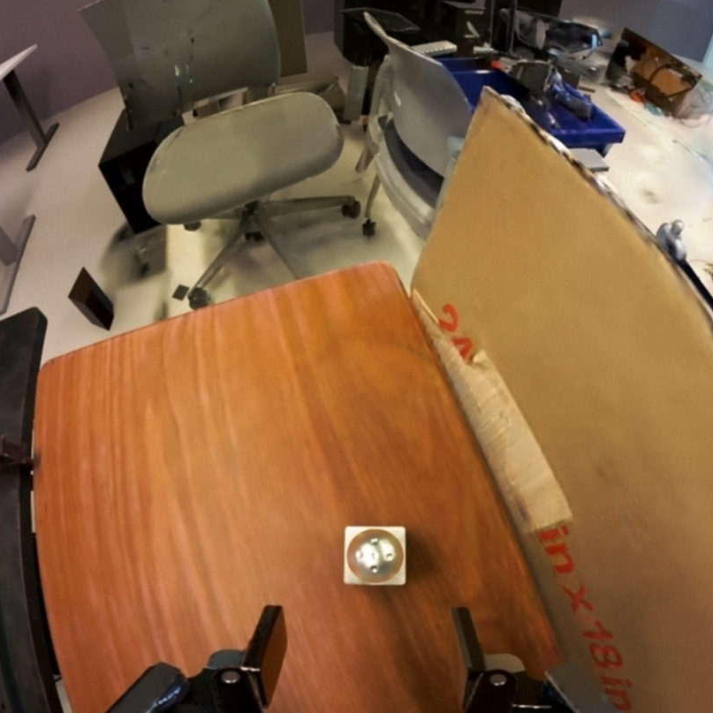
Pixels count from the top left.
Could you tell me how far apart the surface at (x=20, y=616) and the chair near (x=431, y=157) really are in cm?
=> Just about 87.7 centimeters.
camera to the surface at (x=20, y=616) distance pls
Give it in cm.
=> It's 20.0 centimeters away.
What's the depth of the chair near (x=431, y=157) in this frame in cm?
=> The depth is 69.8 centimeters.
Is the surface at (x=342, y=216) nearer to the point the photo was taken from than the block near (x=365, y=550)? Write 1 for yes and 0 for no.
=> 0
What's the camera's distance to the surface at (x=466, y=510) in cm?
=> It's roughly 23.8 centimeters from the lens.
